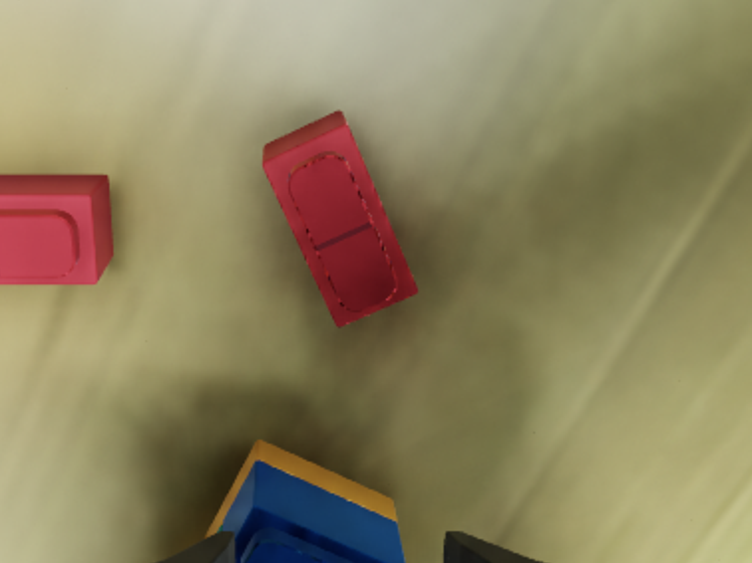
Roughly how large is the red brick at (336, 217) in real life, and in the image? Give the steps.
Real size ≈ 3.4 cm
Endpoints: (298, 129), (376, 310)
Size in the image = sqrt((376 - 298)^2 + (310 - 129)^2) = 197 px
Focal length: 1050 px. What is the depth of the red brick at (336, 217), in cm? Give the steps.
Distance from the camera = focal length * real size / size in the image = 1050 * 3.4 / 197 = 18.1 cm
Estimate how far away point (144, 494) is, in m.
0.216
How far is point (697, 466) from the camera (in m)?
0.216
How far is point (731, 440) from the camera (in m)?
0.214
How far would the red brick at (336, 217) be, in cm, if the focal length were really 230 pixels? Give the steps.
Distance from the camera = focal length * real size / size in the image = 230 * 3.4 / 197 = 4.0 cm
